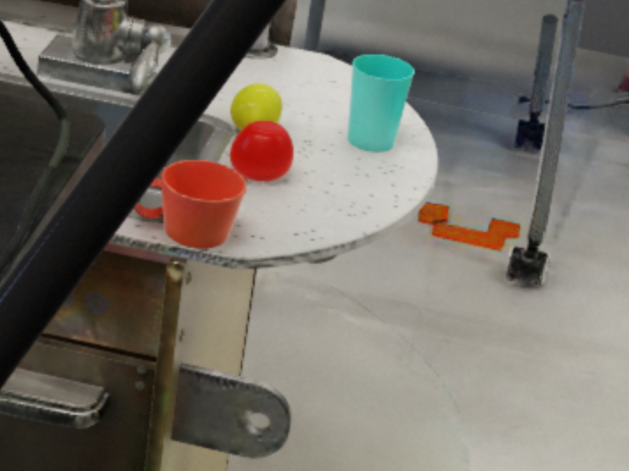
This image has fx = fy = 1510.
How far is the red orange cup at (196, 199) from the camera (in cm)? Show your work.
True span ≈ 6.5 cm
Edge pixels: (170, 237), (222, 165)
Span in pixels = √((222 − 170)² + (237 − 165)²) = 89 px
Distance = focal length × true span / span in pixels = 1510 × 6.5 / 89 = 110.3 cm
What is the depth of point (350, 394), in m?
1.882
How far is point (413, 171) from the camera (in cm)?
117.5
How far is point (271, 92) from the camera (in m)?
1.184
